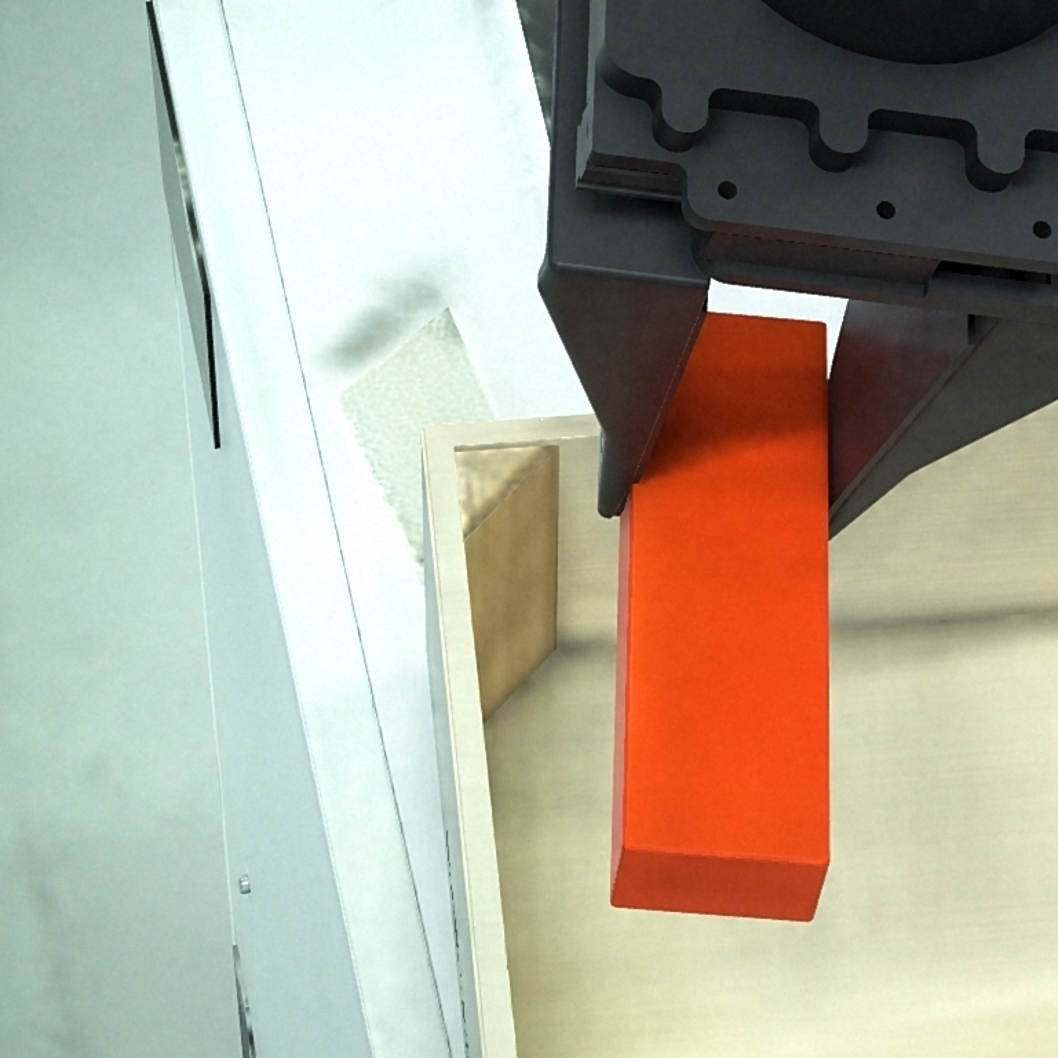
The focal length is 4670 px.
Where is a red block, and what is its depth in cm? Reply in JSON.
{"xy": [708, 836], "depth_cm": 61.2}
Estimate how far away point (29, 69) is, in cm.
189.1
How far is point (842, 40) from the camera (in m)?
0.573
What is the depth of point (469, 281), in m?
0.797
